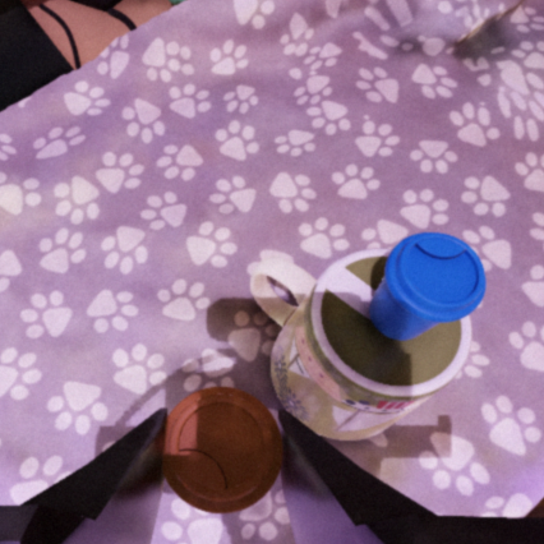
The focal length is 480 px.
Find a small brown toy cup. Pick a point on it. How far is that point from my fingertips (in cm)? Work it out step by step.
Where the fingertips would meet: at (220, 425), depth ~ 13.8 cm
Small brown toy cup: at (234, 451), depth ~ 12.7 cm
Ahead = object depth - fingertip depth = 12.7 - 13.8 = -1.1 cm
Right of the fingertips ~ 0.3 cm
Down from the fingertips ~ 0.5 cm
Total distance = sqrt(ahead**2 + right**2 + down**2) = sqrt((-1.1)**2 + 0.3**2 + 0.5**2) = 1.2 cm
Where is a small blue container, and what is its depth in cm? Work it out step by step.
Position in the image: (438, 267)
Edge pixels: (370, 304), (480, 259)
Apparent size = sqrt((480 - 370)**2 + (304 - 259)**2) = 119 px
True size ~ 4.7 cm
Depth = focal length * true size / apparent size = 480 * 4.7 / 119 = 19.0 cm
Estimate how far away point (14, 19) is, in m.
0.43
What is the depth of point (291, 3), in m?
0.40
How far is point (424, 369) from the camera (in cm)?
21.8
